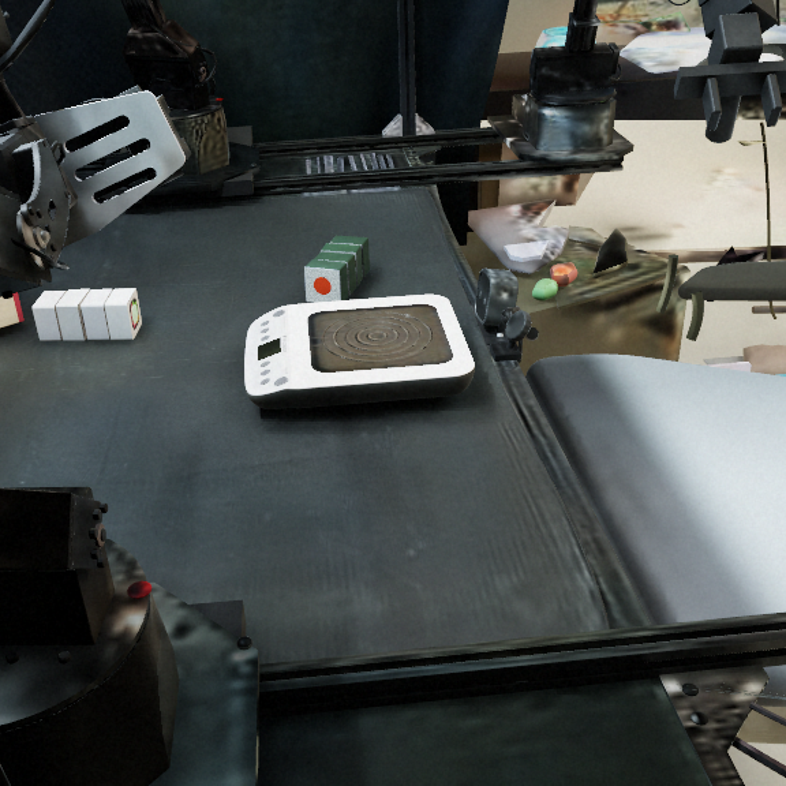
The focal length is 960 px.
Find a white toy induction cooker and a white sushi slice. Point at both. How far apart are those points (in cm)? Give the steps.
White toy induction cooker: pixel (324, 348), depth ≈ 78.3 cm
White sushi slice: pixel (90, 318), depth ≈ 88.0 cm
Difference across the image ≈ 21.9 cm
Depth difference = 88.0 − 78.3 = 9.7 cm
Straight-line distance = √(difference across the image² + depth difference²) = √(21.9² + 9.7²) = 24.0 cm
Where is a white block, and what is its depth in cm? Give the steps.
Position in the image: (124, 310)
Opposite edges: (119, 289), (127, 339)
Span in pixels = √((127 − 119)² + (339 − 289)²) = 51 px
Real span ≈ 4.9 cm
Depth = focal length × real span ÷ span in pixels = 960 × 4.9 ÷ 51 = 92.2 cm
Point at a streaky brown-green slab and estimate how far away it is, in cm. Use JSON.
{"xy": [624, 277], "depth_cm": 139.4}
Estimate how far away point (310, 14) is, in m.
1.333
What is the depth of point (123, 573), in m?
0.438
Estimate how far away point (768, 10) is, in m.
0.816
